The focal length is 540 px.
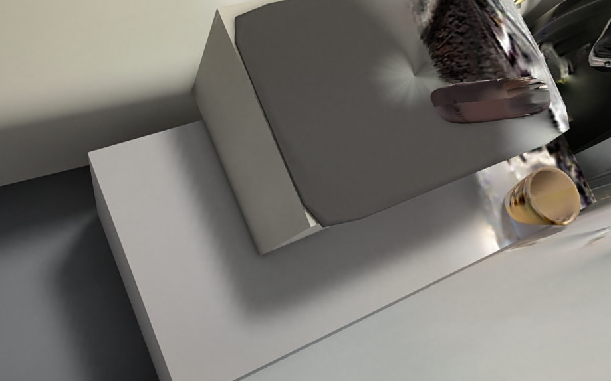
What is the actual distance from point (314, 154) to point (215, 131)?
25.4 cm

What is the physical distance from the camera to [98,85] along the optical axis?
31.47 inches

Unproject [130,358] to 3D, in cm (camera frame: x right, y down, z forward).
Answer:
(-38.1, 36.5, 116.7)

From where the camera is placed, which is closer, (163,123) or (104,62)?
(104,62)

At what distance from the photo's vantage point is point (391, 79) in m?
0.717

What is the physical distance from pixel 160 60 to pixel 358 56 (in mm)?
327

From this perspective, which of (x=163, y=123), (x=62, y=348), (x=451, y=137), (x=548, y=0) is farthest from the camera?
(x=548, y=0)

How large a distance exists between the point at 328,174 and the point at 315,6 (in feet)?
0.757

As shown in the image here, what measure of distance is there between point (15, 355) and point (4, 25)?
0.683 meters

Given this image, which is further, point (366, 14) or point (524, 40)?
point (524, 40)

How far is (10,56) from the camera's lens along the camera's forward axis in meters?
0.763

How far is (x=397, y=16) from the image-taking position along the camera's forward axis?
0.747 m

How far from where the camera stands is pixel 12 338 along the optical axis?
1.105m

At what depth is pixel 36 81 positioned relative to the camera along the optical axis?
765 mm

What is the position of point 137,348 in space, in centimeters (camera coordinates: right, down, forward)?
(-36.9, 34.6, 117.6)

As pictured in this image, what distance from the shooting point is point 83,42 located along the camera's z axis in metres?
0.806

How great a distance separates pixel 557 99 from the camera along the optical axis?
80.6 centimetres
